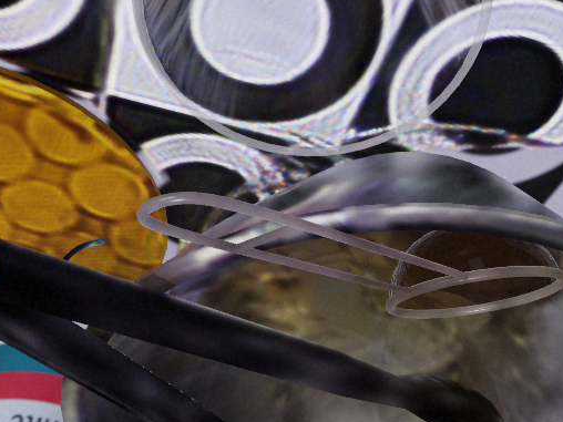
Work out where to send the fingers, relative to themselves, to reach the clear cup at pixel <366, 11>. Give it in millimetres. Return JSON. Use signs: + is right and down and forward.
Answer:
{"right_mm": 18, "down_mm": -29, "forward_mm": 91}
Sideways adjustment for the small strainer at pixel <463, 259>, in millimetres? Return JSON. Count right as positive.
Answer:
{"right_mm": 63}
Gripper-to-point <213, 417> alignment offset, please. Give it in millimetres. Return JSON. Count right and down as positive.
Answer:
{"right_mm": -37, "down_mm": 135}
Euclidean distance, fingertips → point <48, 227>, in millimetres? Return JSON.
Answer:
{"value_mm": 225}
